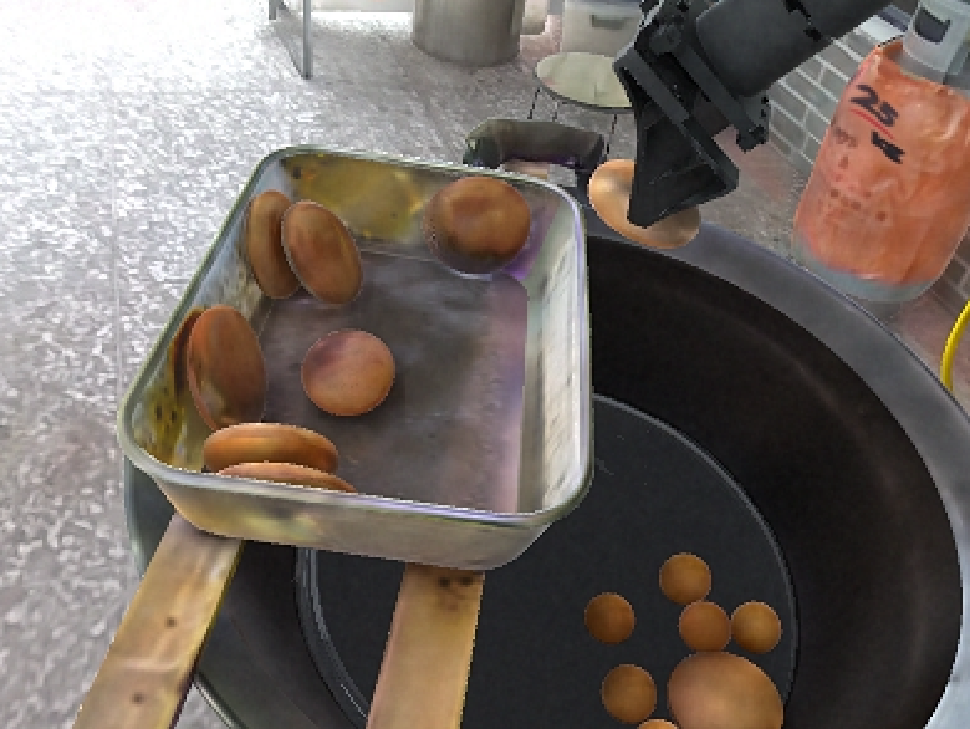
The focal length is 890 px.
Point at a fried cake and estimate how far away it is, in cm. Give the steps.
Position in the image: (478, 220)
Endpoints: (423, 225), (532, 225)
Size in the image = 532 - 423 = 109 px
Physical size ≈ 8.5 cm
Distance = focal length * physical size / size in the image = 890 * 8.5 / 109 = 69.4 cm
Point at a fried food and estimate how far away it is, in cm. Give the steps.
Position in the image: (344, 384)
Endpoints: (307, 392), (389, 351)
Size in the image = sqrt((389 - 307)^2 + (392 - 351)^2) = 92 px
Physical size ≈ 6.2 cm
Distance = focal length * physical size / size in the image = 890 * 6.2 / 92 = 60.0 cm
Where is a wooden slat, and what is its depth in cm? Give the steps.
Position in the image: (182, 568)
Endpoints: (124, 617), (203, 655)
Size in the image = sqrt((203 - 124)^2 + (655 - 617)^2) = 88 px
Physical size ≈ 4.6 cm
Distance = focal length * physical size / size in the image = 890 * 4.6 / 88 = 46.5 cm
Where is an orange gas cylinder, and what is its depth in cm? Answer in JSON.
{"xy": [904, 153], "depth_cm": 166.3}
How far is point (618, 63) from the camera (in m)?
0.481
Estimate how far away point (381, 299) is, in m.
0.672
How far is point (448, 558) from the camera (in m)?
0.477
